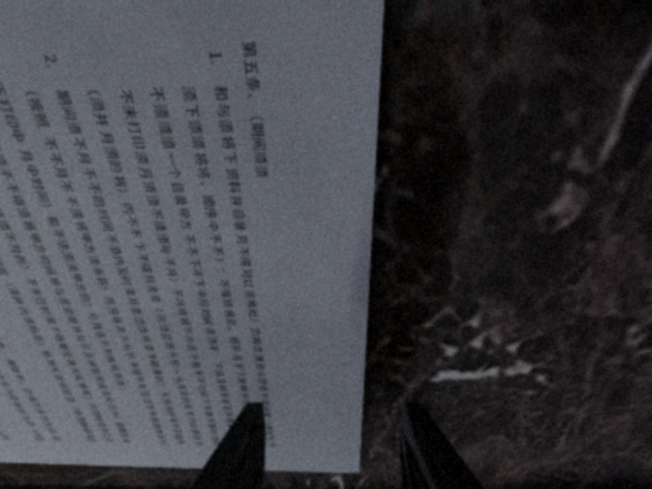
Query: Work out how far the spot at pixel [344, 194] is from the camera's viewpoint. Tell me briefly.
Result: 10.5 centimeters.
Query: Work out how far the spot at pixel [501, 466] is from the camera's viewpoint. Tell me briefly.
Result: 17.0 centimeters.
Query: Work out how far the spot at pixel [87, 332] is from the camera's viewpoint. Tell me briefly.
Result: 13.4 centimeters.
Query: Work out how far the spot at pixel [645, 428] is from the camera's viewpoint. Tell me briefly.
Result: 15.3 centimeters.
Query: Work out how far the spot at pixel [592, 6] is from the camera's viewpoint. Tell me briefly.
Result: 8.4 centimeters.
Query: Work out how far the spot at pixel [436, 235] is from the camera's viewpoint. Tell me briefly.
Result: 11.3 centimeters.
Query: distance from camera to the spot at pixel [385, 397]? Answer in a sentence.
Result: The spot at pixel [385, 397] sits about 15.0 centimeters away.
